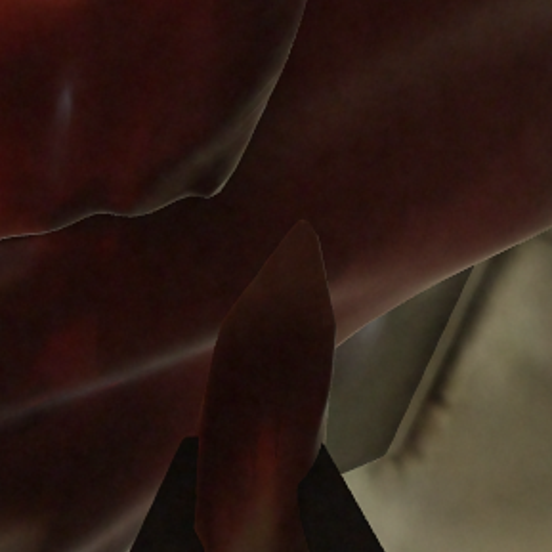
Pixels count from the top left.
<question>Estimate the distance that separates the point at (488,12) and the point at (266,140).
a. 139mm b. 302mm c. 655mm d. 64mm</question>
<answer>d</answer>
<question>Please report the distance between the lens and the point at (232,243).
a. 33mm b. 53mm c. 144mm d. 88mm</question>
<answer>c</answer>
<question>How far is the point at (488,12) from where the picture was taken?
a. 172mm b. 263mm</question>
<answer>a</answer>
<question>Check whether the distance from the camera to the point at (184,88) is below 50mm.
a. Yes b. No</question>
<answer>b</answer>
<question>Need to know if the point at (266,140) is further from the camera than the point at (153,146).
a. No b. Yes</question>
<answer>b</answer>
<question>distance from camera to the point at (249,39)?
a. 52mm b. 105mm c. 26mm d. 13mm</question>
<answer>b</answer>
